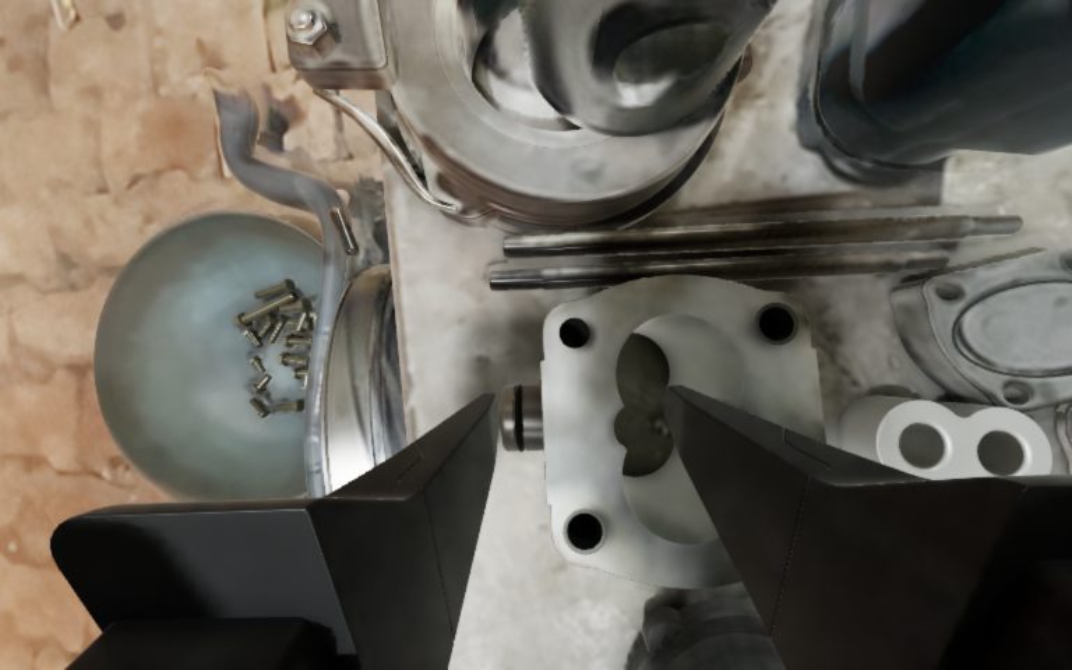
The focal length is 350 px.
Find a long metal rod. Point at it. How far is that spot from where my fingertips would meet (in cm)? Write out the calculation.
Where the fingertips would meet: at (581, 406), depth ≈ 10.8 cm
Long metal rod: at (744, 265), depth ≈ 17.8 cm
Ahead = object depth - fingertip depth = 17.8 - 10.8 = 7.0 cm
Right of the fingertips ≈ 9.2 cm
Down from the fingertips ≈ -5.7 cm
Distance = sqrt(ahead^2 + right^2 + down^2) = sqrt(7.0^2 + 9.2^2 + (-5.7)^2) = 12.9 cm
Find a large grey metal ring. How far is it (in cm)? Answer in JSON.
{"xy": [630, 179], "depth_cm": 15.9}
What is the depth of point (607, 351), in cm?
12.0
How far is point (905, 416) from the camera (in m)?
0.160
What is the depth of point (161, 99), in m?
0.578
